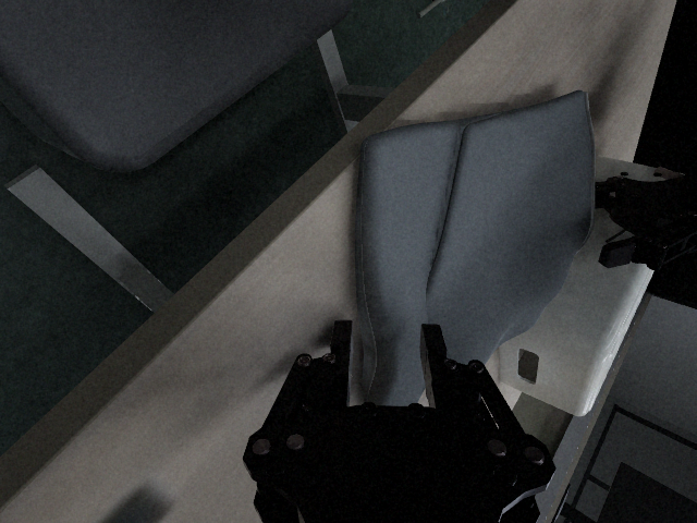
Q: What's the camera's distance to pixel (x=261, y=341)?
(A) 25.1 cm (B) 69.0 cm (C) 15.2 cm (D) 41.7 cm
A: (C) 15.2 cm
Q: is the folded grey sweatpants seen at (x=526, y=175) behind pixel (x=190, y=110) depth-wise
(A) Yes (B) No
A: (B) No
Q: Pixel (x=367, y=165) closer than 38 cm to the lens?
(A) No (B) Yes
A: (B) Yes
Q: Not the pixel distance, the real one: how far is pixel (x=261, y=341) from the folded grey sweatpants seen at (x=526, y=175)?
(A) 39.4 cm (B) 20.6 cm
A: (B) 20.6 cm
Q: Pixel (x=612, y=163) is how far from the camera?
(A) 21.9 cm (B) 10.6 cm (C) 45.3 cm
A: (C) 45.3 cm
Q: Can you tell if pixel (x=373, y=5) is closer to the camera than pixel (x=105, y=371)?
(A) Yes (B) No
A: (B) No
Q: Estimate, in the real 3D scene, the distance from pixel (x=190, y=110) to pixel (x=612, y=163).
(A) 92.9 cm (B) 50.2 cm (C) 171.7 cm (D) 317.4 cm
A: (B) 50.2 cm
